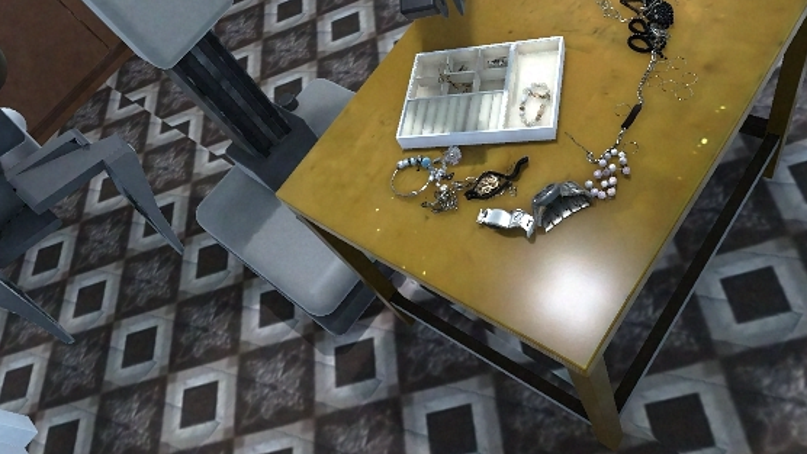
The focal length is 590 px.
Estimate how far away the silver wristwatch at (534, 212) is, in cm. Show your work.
Physical span ≈ 12.3 cm
Edges: (491, 229), (589, 192)
Span in the image = √((589 − 491)² + (229 − 192)²) = 105 px
Distance = focal length × physical span ÷ span in the image = 590 × 12.3 ÷ 105 = 69.1 cm
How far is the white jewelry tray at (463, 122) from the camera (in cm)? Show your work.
Physical span ≈ 22.2 cm
Edges: (405, 97), (560, 87)
Span in the image = √((560 − 405)² + (97 − 87)²) = 155 px
Distance = focal length × physical span ÷ span in the image = 590 × 22.2 ÷ 155 = 84.5 cm
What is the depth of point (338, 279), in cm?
117.7
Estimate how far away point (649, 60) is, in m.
0.766
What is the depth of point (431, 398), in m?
1.190
